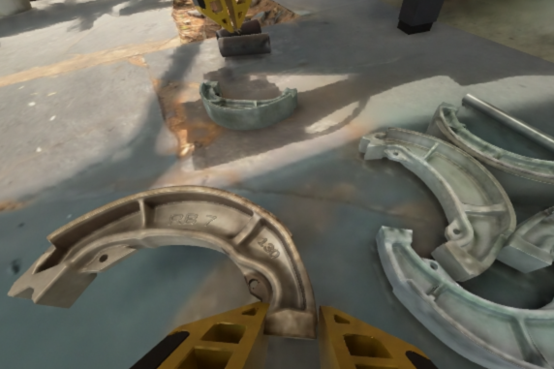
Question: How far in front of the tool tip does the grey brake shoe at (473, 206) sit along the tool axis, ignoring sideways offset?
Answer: The grey brake shoe at (473, 206) is 63 mm ahead.

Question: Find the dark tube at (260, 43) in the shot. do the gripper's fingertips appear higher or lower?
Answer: The gripper's fingertips are lower in the shot.

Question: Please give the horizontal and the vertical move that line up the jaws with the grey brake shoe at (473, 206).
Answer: I'd say 113 mm to the right and 29 mm up.

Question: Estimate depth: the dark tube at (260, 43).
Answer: I'd say 326 mm.

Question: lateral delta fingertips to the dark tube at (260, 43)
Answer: Estimate: 68 mm to the left.

